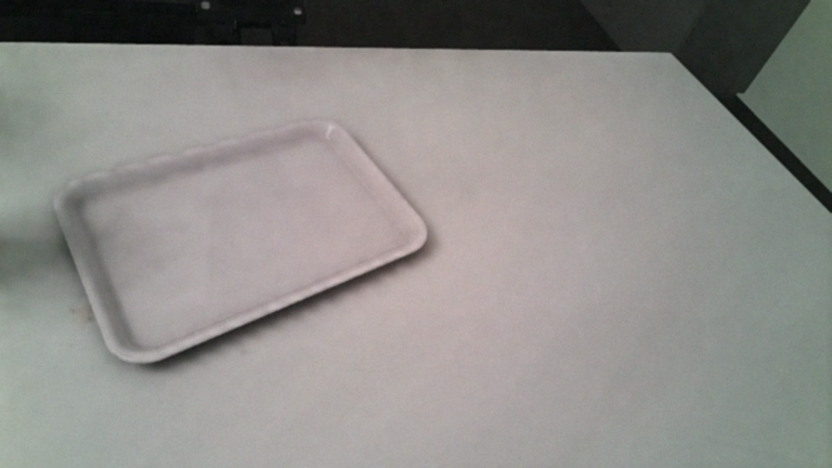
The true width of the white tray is 25.8 centimetres.
